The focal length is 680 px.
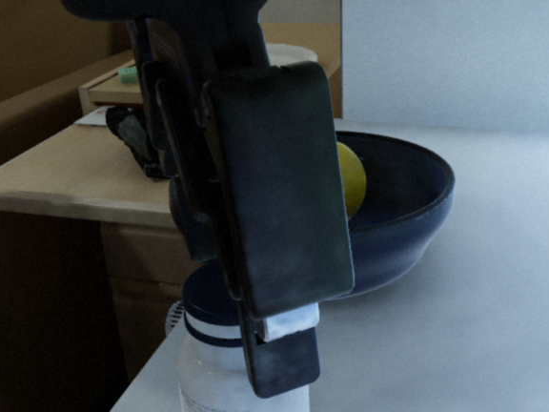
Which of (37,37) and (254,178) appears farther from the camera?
(37,37)

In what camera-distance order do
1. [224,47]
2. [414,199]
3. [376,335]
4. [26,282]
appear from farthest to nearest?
[26,282] → [414,199] → [376,335] → [224,47]

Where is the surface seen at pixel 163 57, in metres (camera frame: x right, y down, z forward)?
(-0.035, -0.047, 0.214)

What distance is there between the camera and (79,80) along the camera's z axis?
1.309m

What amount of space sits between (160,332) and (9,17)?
85.7 centimetres

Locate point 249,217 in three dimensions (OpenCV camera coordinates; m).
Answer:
(-0.006, 0.003, 0.155)

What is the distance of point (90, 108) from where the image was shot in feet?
3.654

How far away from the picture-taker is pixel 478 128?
0.699 meters

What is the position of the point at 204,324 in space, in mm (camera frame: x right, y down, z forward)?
(-24, 41, 235)

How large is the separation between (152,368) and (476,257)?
0.755 feet

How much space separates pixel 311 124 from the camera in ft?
0.502

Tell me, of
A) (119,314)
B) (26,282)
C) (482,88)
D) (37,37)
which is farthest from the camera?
(37,37)

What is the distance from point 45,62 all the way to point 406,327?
1379mm

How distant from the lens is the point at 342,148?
0.478m

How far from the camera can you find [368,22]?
690 millimetres

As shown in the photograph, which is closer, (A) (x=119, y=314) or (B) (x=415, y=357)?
(B) (x=415, y=357)

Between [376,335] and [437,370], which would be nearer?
[437,370]

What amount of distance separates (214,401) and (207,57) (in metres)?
0.126

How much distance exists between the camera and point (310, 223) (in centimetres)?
16.0

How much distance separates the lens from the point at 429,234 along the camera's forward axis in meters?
0.392

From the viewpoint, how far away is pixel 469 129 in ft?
2.289

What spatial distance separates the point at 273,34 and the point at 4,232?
2.167ft

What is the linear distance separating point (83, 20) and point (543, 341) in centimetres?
137.9
